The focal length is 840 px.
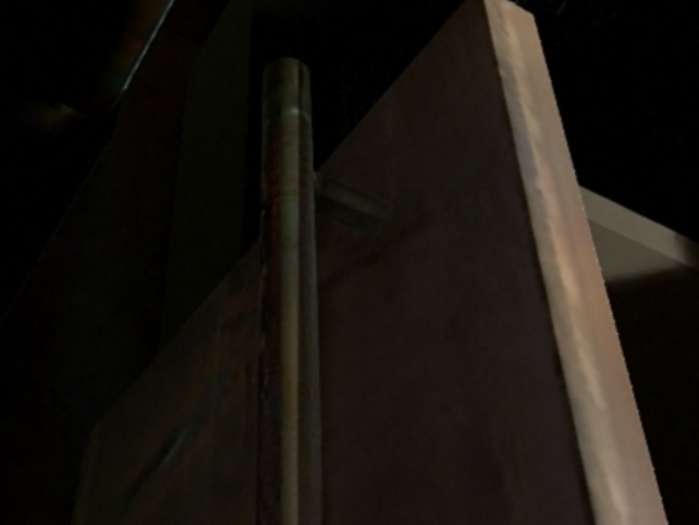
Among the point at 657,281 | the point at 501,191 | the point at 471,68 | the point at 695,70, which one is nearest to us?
the point at 501,191

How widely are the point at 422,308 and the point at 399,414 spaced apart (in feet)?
0.077

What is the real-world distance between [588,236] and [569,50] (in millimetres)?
286

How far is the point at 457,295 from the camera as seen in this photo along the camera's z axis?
17.4cm

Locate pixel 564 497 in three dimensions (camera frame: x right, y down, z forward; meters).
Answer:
(0.034, 0.037, 0.132)

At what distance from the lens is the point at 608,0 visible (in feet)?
1.369

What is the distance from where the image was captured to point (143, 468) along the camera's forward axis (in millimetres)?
309

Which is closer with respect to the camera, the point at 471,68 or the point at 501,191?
the point at 501,191

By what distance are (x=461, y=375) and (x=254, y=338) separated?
10.6 cm

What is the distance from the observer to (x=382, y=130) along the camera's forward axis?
0.747 feet

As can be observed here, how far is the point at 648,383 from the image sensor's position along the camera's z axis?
29.6cm

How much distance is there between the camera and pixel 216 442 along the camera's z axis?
25.8cm

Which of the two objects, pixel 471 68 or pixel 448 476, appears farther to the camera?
pixel 471 68

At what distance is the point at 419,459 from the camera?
16.7 cm

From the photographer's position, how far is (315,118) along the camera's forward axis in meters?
0.692

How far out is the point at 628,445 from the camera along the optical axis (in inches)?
5.53

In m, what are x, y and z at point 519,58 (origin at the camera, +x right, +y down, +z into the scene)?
(0.039, -0.047, 0.198)

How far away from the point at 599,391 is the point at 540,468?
1.8 centimetres

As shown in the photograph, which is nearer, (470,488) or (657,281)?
(470,488)

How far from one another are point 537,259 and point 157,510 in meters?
0.183

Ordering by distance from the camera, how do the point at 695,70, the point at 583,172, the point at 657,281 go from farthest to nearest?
the point at 583,172 > the point at 695,70 > the point at 657,281

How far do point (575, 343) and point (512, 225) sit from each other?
2.9 centimetres

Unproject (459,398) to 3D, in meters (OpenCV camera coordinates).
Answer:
(0.021, 0.027, 0.162)
